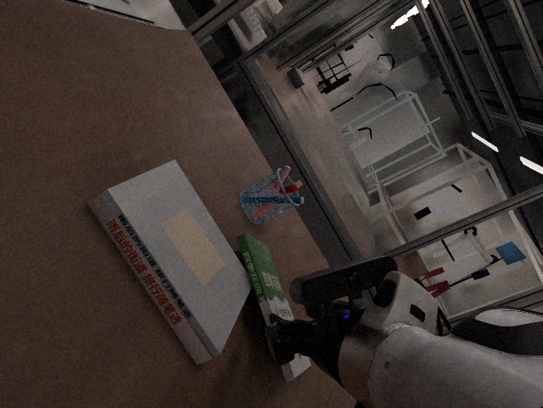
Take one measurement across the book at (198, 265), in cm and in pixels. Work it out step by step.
Real span ~ 23.4 cm
Endpoints: (136, 176), (236, 320)
Span in pixels = sqrt((236 - 136)**2 + (320 - 176)**2) = 175 px
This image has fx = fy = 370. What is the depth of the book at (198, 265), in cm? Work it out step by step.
Distance from the camera = focal length * real span / span in pixels = 370 * 23.4 / 175 = 49.5 cm
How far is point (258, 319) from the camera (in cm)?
63.4
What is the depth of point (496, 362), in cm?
25.8
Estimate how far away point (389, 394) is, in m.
0.300
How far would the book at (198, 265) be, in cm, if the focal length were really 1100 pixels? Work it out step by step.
Distance from the camera = focal length * real span / span in pixels = 1100 * 23.4 / 175 = 147.1 cm
